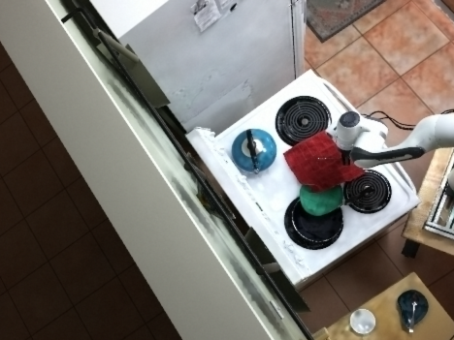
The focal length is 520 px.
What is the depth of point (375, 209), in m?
2.192
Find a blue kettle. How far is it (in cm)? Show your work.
Pixel: (264, 160)
Endpoints: (230, 151), (276, 151)
Apparent span = 276 - 230 = 46 px
True span ≈ 19.7 cm
Distance from the camera = focal length * true span / apparent span = 520 * 19.7 / 46 = 222.7 cm
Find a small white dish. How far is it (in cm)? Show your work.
Pixel: (367, 322)
Endpoints: (354, 330), (371, 313)
Apparent span = sqrt((371 - 354)^2 + (330 - 313)^2) = 24 px
True span ≈ 9.8 cm
Distance from the camera = focal length * true span / apparent span = 520 * 9.8 / 24 = 212.3 cm
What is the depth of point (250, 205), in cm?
208.5
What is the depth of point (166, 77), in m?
2.153
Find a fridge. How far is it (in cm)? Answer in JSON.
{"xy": [301, 29], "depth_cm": 250.1}
